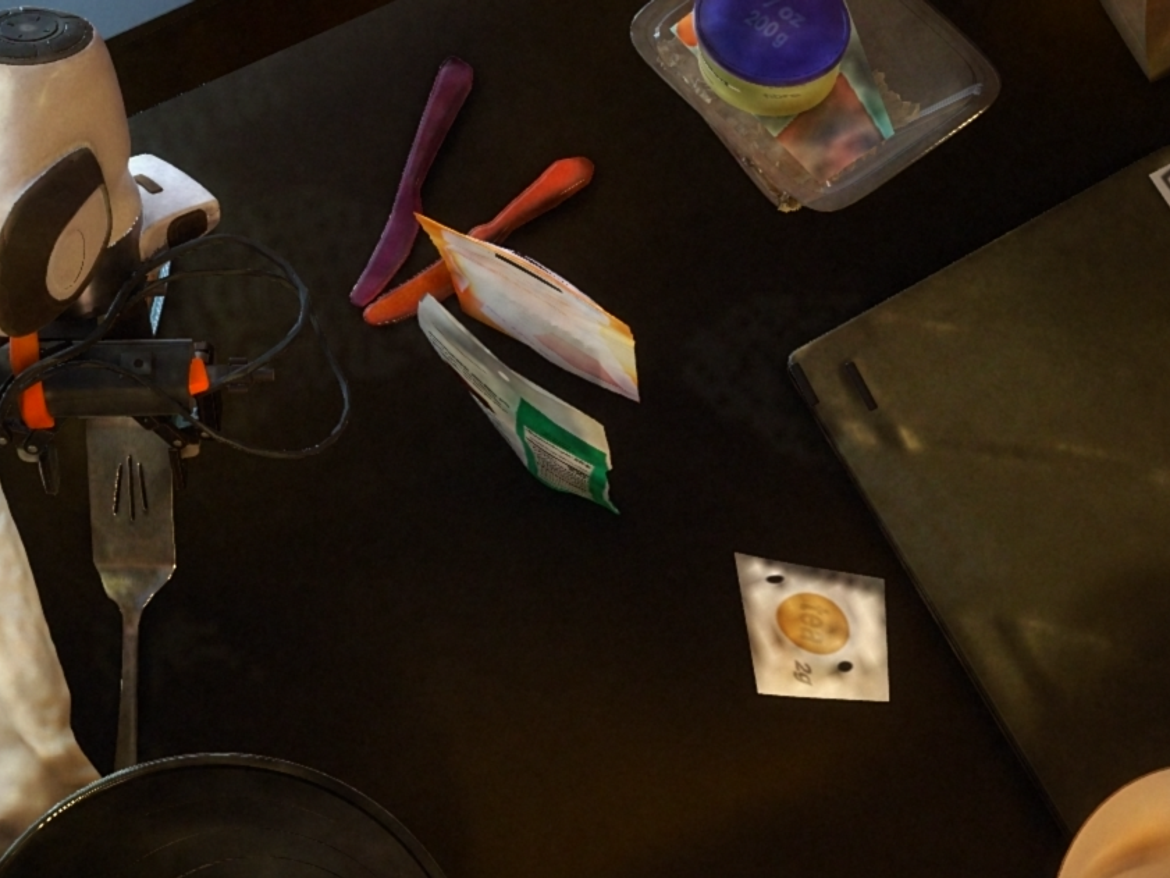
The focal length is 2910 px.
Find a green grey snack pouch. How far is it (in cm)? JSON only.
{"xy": [566, 433], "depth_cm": 166.9}
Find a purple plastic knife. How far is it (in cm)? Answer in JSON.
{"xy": [404, 217], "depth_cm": 188.1}
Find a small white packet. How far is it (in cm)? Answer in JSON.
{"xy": [796, 607], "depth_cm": 181.3}
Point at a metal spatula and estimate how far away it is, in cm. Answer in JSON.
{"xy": [123, 544], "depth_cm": 183.0}
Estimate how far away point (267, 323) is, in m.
1.87
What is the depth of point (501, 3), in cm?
191.9
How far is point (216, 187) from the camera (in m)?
1.90
